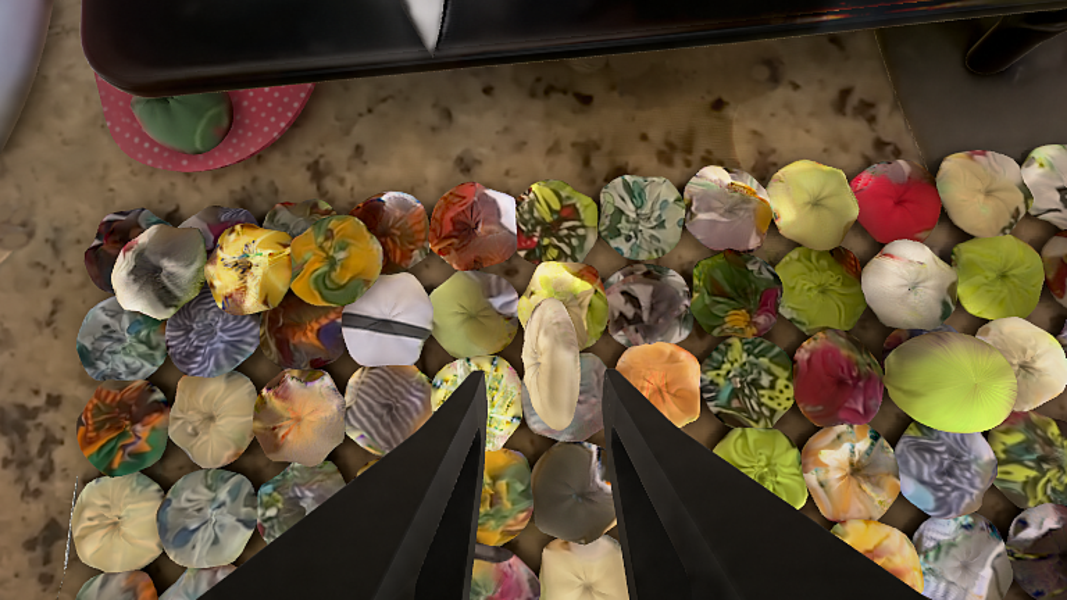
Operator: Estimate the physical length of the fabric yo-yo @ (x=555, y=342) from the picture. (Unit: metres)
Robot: 0.04
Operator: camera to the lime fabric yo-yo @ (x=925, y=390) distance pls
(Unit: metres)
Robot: 0.14
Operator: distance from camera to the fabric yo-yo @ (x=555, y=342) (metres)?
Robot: 0.14
